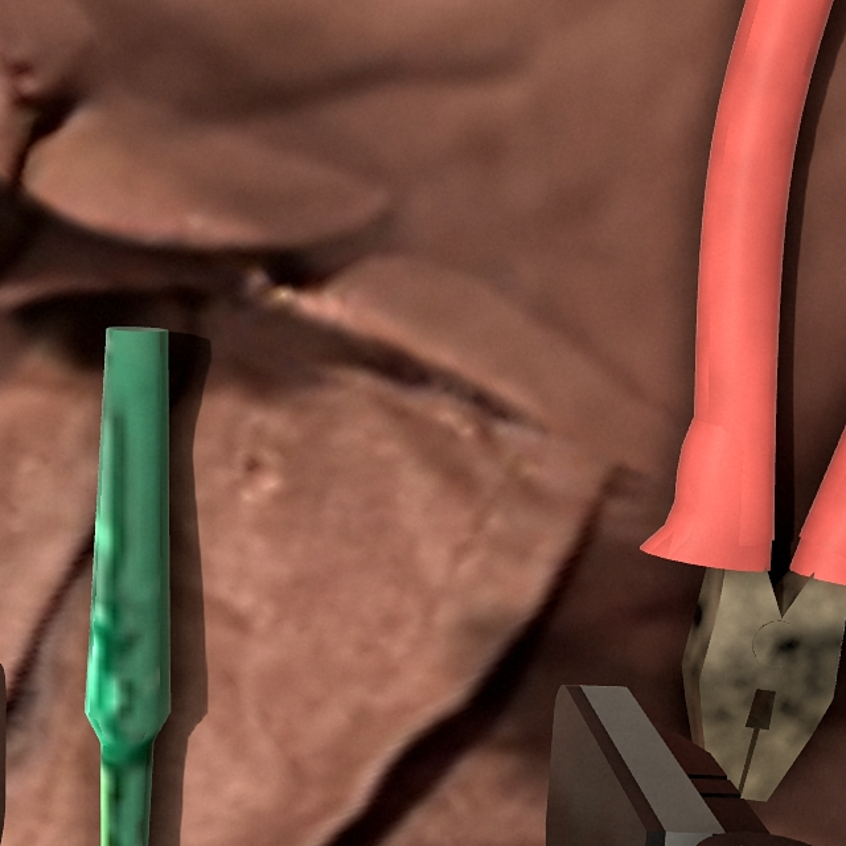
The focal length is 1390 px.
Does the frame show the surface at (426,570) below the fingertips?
No.
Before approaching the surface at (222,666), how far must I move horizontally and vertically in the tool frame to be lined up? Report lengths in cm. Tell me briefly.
Go 1.2 cm left and 2.9 cm down.
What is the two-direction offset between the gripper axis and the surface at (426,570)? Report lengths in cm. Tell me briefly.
Move the gripper 2.7 cm right and 1.0 cm down.
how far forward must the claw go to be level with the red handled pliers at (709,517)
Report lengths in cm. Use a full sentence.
Only counting the approach direction, the red handled pliers at (709,517) is forward of the fingertip plane by 10.2 cm.
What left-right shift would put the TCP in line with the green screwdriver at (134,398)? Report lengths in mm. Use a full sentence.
The horizontal offset in the image from the tool tip to the green screwdriver at (134,398) is 26 mm left.
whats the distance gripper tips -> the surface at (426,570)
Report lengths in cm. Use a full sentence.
The surface at (426,570) is located 11.4 cm from the end effector's fingertips.
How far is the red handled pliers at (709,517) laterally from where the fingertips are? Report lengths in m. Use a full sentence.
The left/right gap between the gripper fingers and the red handled pliers at (709,517) measures 0.077 m right.
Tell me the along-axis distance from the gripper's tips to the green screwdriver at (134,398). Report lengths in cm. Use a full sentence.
The fingertips would draw level with the green screwdriver at (134,398) after a forward move of 9.8 cm.
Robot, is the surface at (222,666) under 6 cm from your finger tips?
No
